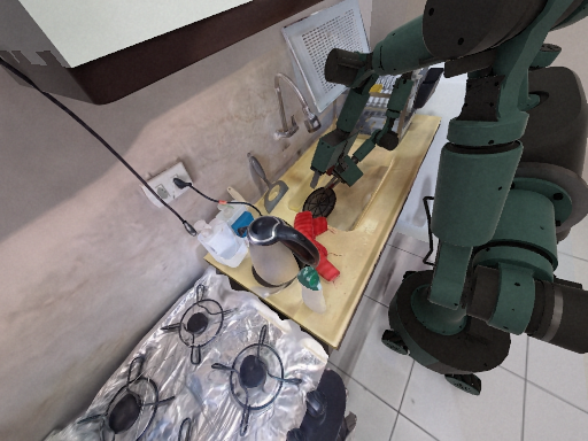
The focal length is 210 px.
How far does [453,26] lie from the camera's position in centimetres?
15.6

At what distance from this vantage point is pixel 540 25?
154mm

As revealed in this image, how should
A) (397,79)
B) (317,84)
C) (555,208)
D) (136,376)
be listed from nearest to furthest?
(555,208), (136,376), (397,79), (317,84)

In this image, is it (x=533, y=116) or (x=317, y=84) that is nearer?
(x=533, y=116)

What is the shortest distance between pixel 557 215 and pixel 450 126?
1.024 feet

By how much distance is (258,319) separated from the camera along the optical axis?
0.653 meters

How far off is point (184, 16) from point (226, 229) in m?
0.532

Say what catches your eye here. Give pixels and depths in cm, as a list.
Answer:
- steel kettle (277, 249): 55.3 cm
- yellow sink basin (376, 157): 107.1 cm
- white slotted panel (310, 22): 81.3 cm
- white soap dispenser (211, 237): 64.7 cm
- pan support (240, 403): 52.8 cm

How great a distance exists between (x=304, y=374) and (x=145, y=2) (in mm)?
715

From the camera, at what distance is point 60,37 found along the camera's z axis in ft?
0.535

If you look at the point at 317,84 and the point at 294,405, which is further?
the point at 317,84

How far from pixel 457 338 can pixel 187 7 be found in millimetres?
1414

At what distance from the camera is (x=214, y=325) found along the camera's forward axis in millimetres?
664

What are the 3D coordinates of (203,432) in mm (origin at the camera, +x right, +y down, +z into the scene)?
(-217, 509, 515)

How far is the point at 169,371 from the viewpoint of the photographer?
60.6 cm

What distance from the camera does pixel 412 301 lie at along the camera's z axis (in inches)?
44.45

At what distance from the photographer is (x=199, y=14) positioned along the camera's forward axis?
0.235 m

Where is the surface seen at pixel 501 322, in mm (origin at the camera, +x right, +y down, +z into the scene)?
(263, 129, 272)
